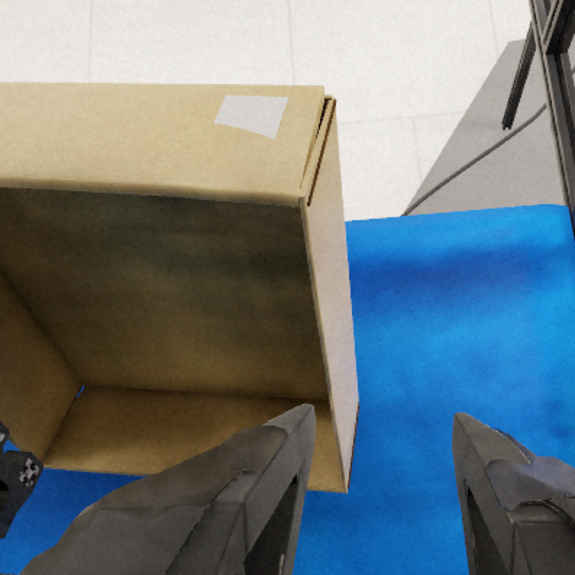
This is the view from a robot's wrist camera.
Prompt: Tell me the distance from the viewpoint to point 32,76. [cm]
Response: 162.1 centimeters

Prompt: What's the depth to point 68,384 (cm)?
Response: 42.3 centimeters

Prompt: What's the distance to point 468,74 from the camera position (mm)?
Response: 1420 millimeters

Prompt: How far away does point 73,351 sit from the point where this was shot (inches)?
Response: 16.1 inches

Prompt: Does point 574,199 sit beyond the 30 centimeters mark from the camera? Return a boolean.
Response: true

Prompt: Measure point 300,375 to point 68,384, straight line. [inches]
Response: 6.5 inches

